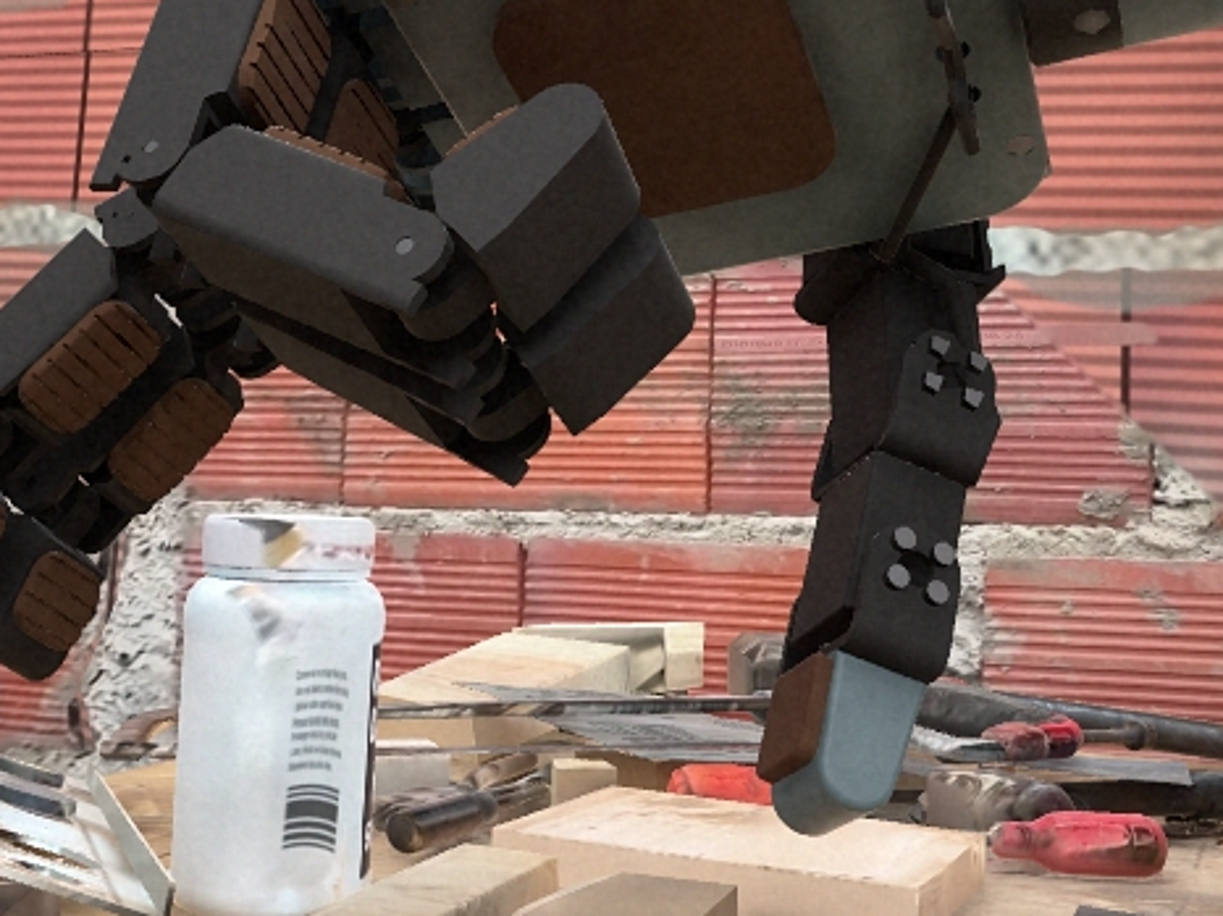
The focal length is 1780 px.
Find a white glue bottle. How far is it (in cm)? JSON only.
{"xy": [276, 673], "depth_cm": 63.1}
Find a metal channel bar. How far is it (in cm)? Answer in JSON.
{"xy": [108, 830], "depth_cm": 64.1}
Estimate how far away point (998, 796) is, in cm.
79.0
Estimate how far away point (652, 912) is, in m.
0.365
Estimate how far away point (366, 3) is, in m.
0.279
